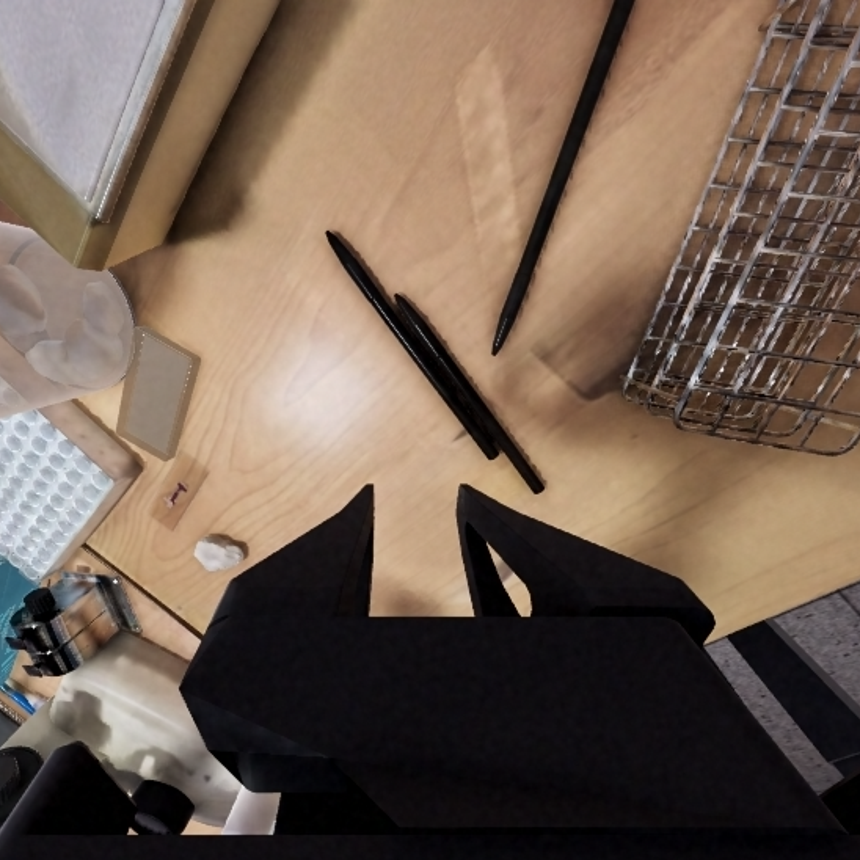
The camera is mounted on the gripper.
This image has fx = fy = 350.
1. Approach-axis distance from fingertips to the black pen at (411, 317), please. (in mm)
95 millimetres
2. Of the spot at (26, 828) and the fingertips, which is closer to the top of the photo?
The fingertips
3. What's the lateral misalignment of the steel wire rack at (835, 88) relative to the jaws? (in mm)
Right: 117 millimetres
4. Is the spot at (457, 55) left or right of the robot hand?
Right
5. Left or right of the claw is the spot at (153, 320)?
Left
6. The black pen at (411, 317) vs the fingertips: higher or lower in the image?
Higher
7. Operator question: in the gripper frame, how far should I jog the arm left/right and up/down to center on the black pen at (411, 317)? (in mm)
Right: 3 millimetres; up: 50 millimetres
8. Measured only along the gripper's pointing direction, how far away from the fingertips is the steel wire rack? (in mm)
32 millimetres
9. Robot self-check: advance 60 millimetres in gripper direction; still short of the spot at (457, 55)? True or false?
True
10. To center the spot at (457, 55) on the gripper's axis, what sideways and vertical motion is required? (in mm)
Right: 20 millimetres; up: 156 millimetres
